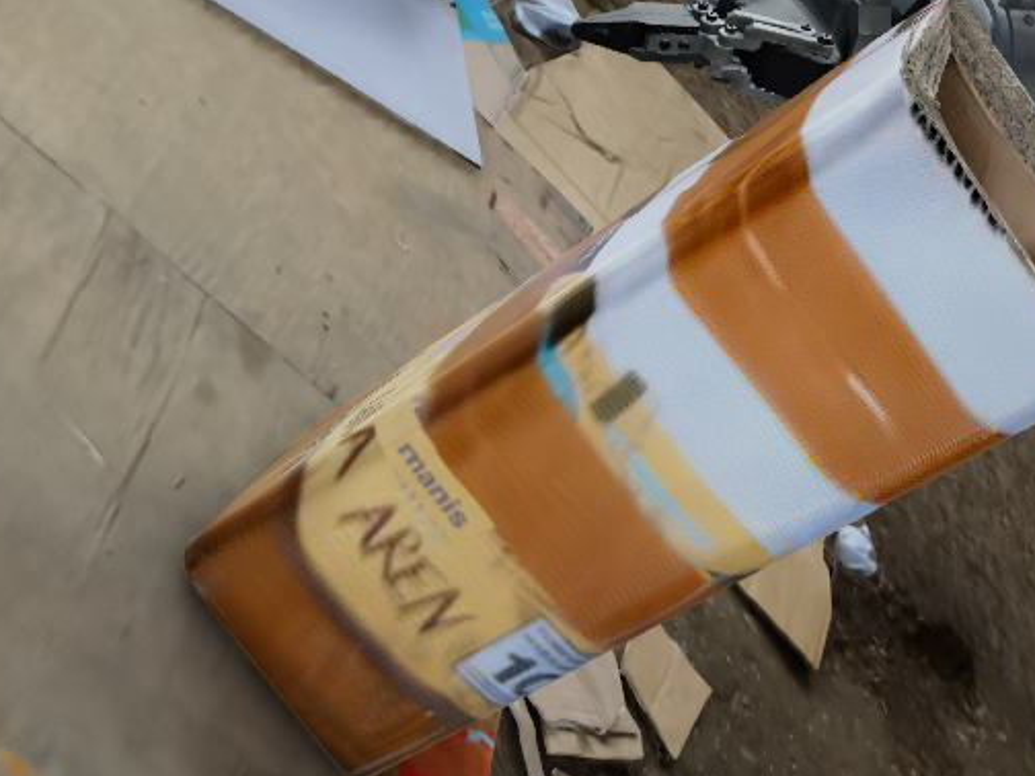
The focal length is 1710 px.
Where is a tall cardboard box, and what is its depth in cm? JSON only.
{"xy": [588, 432], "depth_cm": 48.5}
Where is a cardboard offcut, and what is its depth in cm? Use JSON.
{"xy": [621, 733], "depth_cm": 117.1}
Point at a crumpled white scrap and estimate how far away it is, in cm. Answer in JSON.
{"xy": [549, 27], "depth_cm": 169.8}
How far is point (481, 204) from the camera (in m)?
0.820
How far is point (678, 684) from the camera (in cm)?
125.7
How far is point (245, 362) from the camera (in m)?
0.623
